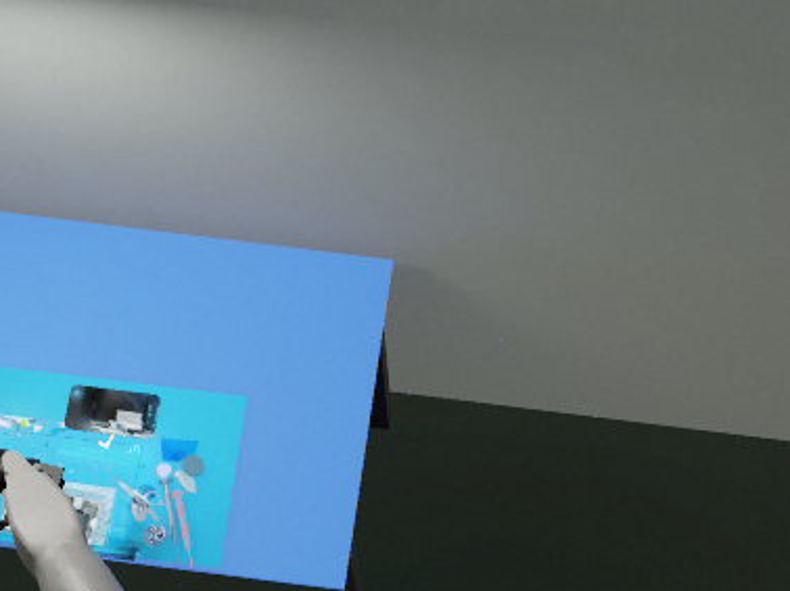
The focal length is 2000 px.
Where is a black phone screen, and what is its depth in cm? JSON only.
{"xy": [138, 414], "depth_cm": 317.4}
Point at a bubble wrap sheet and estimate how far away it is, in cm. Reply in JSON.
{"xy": [93, 491], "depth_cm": 313.7}
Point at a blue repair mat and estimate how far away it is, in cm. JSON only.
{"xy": [1, 395], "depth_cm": 318.4}
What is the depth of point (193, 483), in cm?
314.2
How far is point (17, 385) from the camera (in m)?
3.19
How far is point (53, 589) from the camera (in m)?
2.77
